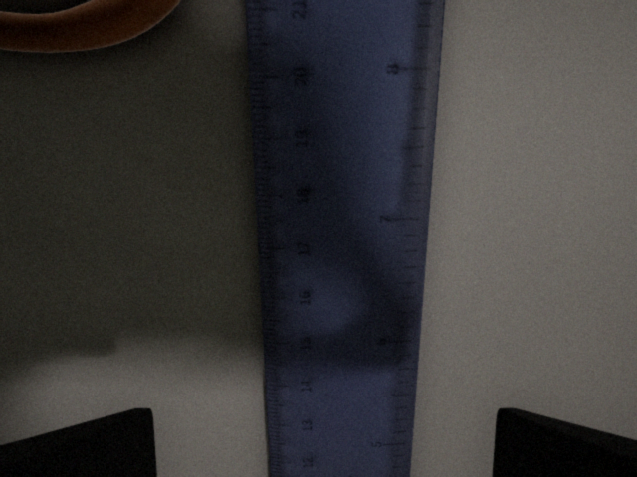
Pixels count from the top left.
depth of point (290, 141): 103mm
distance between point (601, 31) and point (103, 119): 82mm
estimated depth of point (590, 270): 115mm
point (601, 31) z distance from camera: 98mm
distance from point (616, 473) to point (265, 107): 71mm
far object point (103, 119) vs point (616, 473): point (103, 119)
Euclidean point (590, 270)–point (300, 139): 60mm
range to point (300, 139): 103mm
